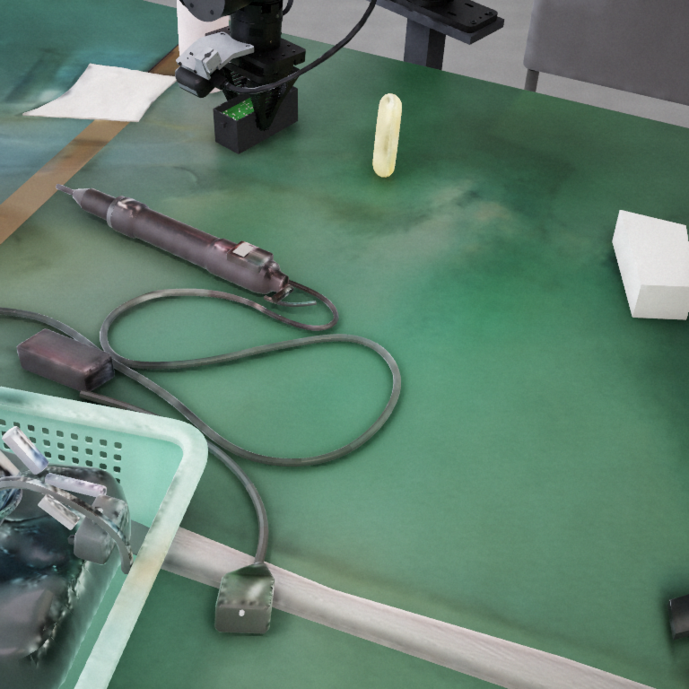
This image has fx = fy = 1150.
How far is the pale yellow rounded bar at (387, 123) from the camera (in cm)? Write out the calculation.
Actual size ≈ 9.5 cm
Edges: (382, 176), (391, 94)
Apparent size = √((391 − 382)² + (176 − 94)²) = 82 px
Distance = focal length × actual size ÷ apparent size = 1150 × 9.5 ÷ 82 = 133.2 cm
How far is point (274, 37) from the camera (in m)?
1.27
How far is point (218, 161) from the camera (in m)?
1.32
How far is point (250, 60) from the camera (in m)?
1.26
